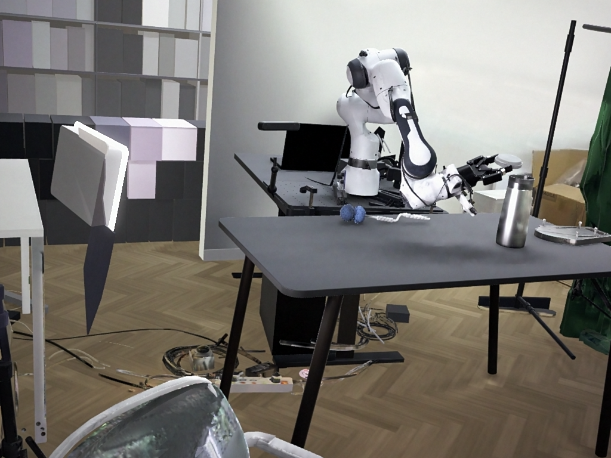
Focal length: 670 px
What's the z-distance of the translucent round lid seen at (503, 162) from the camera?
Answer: roughly 210 cm
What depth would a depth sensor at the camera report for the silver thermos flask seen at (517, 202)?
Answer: roughly 215 cm
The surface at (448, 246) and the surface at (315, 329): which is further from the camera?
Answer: the surface at (315, 329)
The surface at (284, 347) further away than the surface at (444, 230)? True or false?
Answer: true
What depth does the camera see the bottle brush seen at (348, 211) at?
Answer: roughly 229 cm
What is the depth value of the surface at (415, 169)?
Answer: roughly 203 cm
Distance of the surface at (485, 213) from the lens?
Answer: roughly 265 cm
